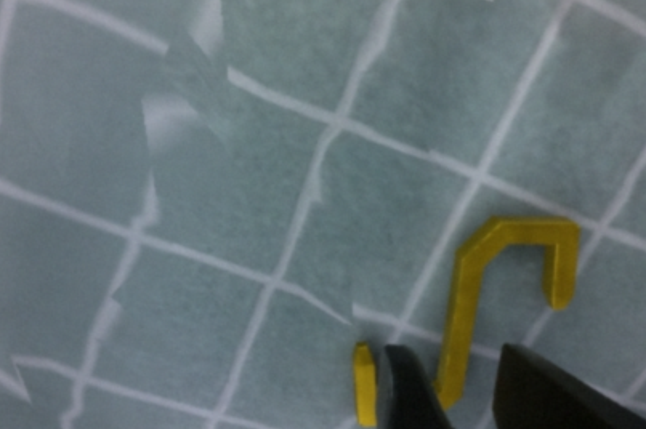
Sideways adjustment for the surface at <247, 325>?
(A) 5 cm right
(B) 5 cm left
(B) 5 cm left
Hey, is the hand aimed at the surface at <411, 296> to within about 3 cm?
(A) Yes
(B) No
(A) Yes
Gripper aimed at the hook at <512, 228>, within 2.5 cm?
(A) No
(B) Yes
(A) No
